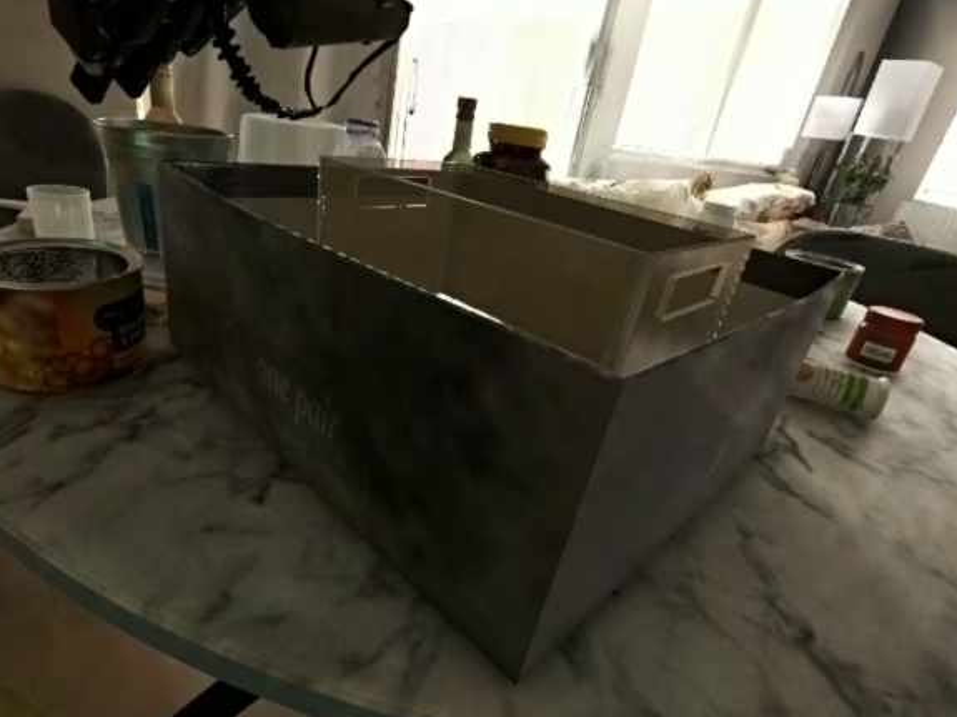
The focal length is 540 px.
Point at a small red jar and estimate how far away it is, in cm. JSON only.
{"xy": [872, 343], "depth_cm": 50.9}
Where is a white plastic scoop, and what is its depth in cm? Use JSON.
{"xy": [74, 203], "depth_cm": 48.7}
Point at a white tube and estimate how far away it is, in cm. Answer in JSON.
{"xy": [852, 386], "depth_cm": 40.5}
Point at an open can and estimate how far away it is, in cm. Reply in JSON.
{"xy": [44, 323], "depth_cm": 27.3}
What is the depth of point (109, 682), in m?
0.874
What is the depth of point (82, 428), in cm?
27.0
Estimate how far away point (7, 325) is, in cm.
27.1
